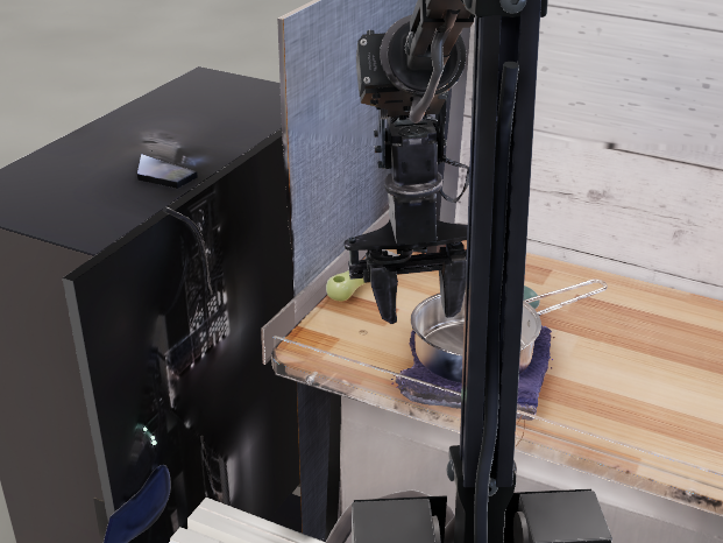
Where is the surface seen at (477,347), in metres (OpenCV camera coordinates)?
(0.044, 0.029, 0.358)

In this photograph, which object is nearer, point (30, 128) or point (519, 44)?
point (519, 44)

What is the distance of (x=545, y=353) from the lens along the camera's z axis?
718 mm

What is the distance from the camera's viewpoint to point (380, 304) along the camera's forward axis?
2.221ft

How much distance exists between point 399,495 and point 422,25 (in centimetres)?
22.7

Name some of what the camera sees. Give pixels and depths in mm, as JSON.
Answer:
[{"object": "flat rectangular slab", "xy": [149, 169], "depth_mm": 963}]

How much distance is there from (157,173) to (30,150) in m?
1.466

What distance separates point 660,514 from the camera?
664mm

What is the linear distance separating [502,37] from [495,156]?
41 mm

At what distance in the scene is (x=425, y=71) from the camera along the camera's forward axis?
52.5cm

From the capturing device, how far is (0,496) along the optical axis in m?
1.327

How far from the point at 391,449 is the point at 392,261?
7.04 inches

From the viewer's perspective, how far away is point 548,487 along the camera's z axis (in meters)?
0.700

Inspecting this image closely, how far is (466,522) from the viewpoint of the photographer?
38.9cm

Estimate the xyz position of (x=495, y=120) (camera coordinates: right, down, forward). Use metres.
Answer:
(0.046, -0.052, 0.327)

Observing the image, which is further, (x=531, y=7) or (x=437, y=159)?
(x=437, y=159)

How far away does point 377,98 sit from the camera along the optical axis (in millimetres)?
545

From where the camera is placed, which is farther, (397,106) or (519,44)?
(397,106)
